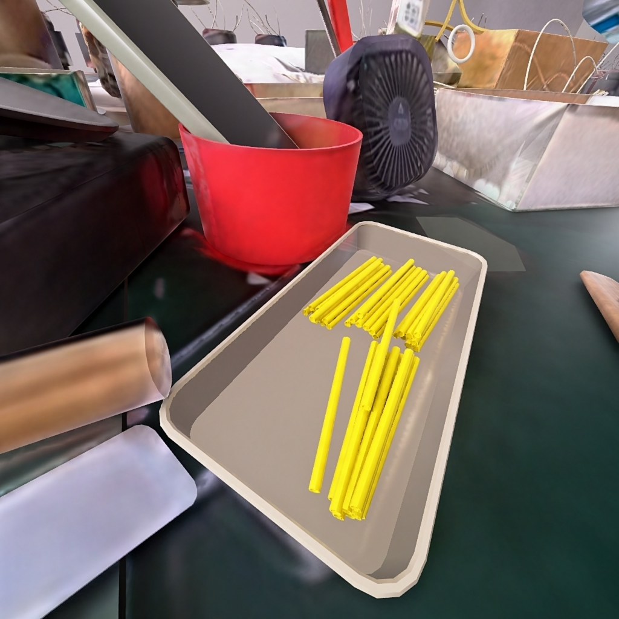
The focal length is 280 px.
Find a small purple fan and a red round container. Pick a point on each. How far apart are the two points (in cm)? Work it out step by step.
Small purple fan: pixel (372, 73), depth ~ 20.0 cm
Red round container: pixel (248, 214), depth ~ 14.1 cm
Offset in the image plane ~ 14.5 cm
Depth offset = 20.0 - 14.1 = 5.9 cm
Distance = sqrt(offset in the image plane**2 + depth offset**2) = sqrt(14.5**2 + 5.9**2) = 15.7 cm
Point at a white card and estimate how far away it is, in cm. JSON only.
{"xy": [134, 496], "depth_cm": 7.2}
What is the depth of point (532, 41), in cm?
45.8
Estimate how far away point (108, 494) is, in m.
0.072
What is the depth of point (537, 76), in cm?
50.7
